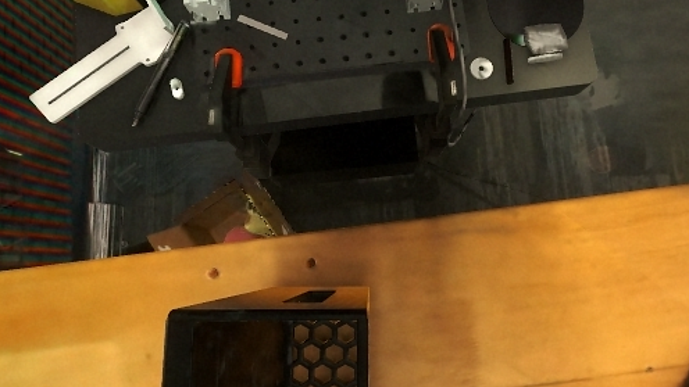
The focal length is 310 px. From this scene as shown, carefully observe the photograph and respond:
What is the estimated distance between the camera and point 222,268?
259 mm

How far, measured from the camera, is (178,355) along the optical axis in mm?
117

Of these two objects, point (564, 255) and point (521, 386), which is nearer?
point (521, 386)

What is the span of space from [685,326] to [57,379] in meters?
0.506

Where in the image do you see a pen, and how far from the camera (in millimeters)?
[142,111], 371 millimeters

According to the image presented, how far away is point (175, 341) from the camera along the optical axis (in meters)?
0.118

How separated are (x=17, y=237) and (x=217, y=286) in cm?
97.9

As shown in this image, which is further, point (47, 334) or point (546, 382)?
point (47, 334)

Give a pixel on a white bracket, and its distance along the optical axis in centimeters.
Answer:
[139, 36], 39.9 centimeters

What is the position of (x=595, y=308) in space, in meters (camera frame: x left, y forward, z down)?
(-0.207, 0.221, 0.096)

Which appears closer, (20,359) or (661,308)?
(661,308)

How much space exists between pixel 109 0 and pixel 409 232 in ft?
1.354

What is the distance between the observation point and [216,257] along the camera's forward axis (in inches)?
10.30

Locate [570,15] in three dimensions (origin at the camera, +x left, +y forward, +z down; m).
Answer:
(-0.265, 0.362, -0.198)

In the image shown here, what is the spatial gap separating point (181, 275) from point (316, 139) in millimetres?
297

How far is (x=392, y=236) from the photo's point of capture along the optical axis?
25.2cm

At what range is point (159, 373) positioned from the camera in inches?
9.56

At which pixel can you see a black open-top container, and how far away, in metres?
(231,386), 0.145 metres

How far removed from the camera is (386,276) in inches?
9.60

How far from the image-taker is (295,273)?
252 mm
